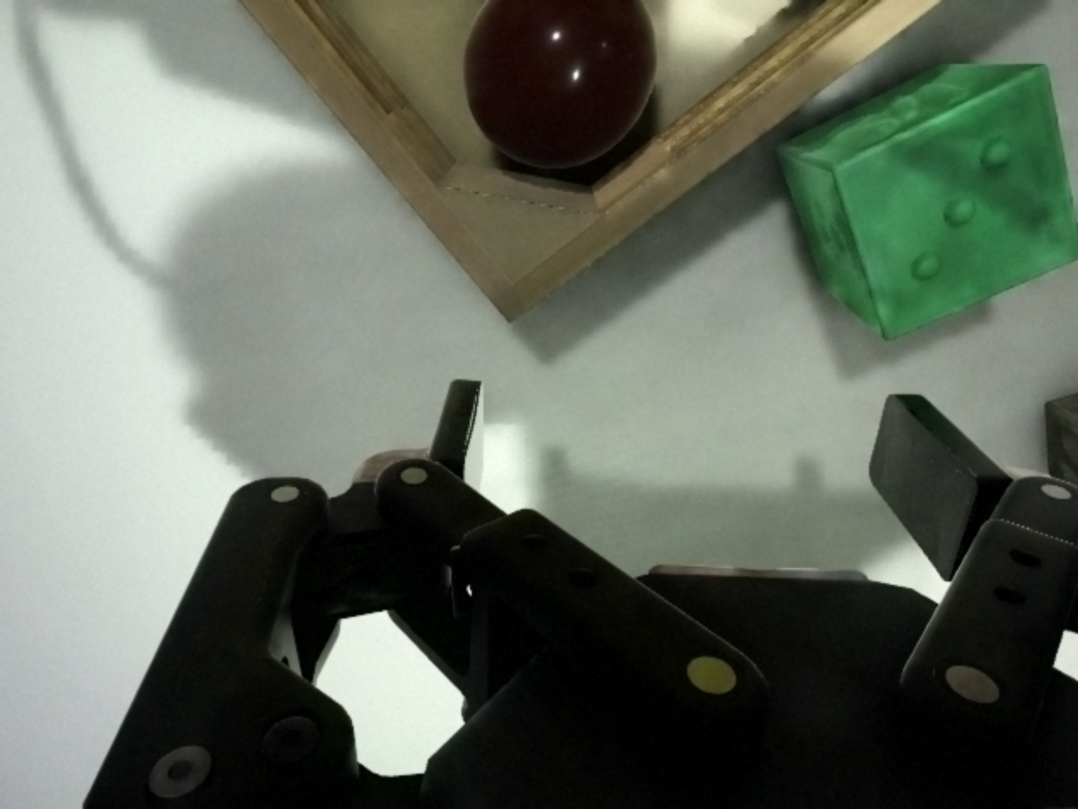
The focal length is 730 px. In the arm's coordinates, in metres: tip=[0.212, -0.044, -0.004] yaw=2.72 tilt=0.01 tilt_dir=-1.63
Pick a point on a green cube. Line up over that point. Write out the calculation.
Green cube: pixel (913, 203)
Spot straight below the gripper: (631, 285)
Gap right in the image: about 0.066 m
Gap up in the image: about 0.039 m
Image right, in the arm's axes = (cos(yaw), sin(yaw)) = (cos(2.72), sin(2.72)) = (-0.912, 0.409)
Image up, in the arm's axes = (-sin(yaw), cos(yaw)) = (-0.409, -0.912)
Move = gap right * image right + gap up * image up = 0.066 * (-0.912, 0.409) + 0.039 * (-0.409, -0.912) = (-0.076, -0.009) m
Goal = tip + move = (0.212, -0.044) + (-0.076, -0.009) = (0.136, -0.053) m
Length of the move = sqrt((-0.076)^2 + (-0.009)^2) = 0.077 m
Lined up before the move (within 0.02 m)? 0.077 >= 0.02, so no
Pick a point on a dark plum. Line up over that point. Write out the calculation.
Dark plum: pixel (544, 86)
Spot straight below the gripper: (631, 285)
Gap right in the image: about -0.032 m
Gap up in the image: about 0.064 m
Image right, in the arm's axes = (cos(yaw), sin(yaw)) = (cos(2.72), sin(2.72)) = (-0.912, 0.409)
Image up, in the arm's axes = (-sin(yaw), cos(yaw)) = (-0.409, -0.912)
Move = gap right * image right + gap up * image up = -0.032 * (-0.912, 0.409) + 0.064 * (-0.409, -0.912) = (0.003, -0.071) m
Goal = tip + move = (0.212, -0.044) + (0.003, -0.071) = (0.215, -0.115) m
Length of the move = sqrt(0.003^2 + (-0.071)^2) = 0.071 m
Lined up before the move (within 0.02 m)? 0.071 >= 0.02, so no
